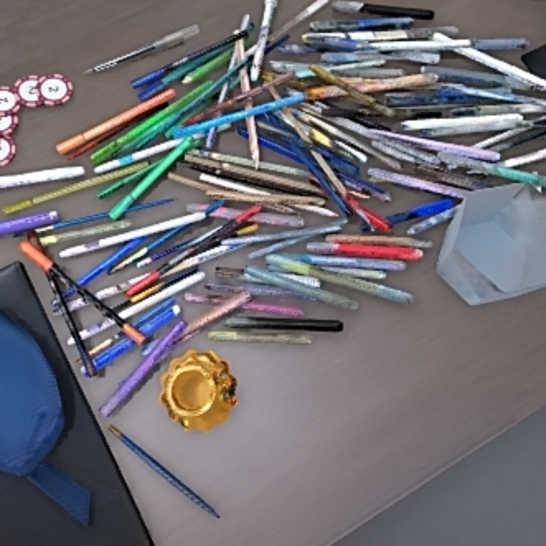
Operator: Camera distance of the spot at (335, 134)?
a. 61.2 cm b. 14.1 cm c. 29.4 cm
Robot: a
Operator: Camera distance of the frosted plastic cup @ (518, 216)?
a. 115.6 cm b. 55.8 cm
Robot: b
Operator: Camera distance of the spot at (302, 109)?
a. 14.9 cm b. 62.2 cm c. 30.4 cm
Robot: b
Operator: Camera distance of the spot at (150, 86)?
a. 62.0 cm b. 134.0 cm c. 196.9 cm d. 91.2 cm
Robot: a
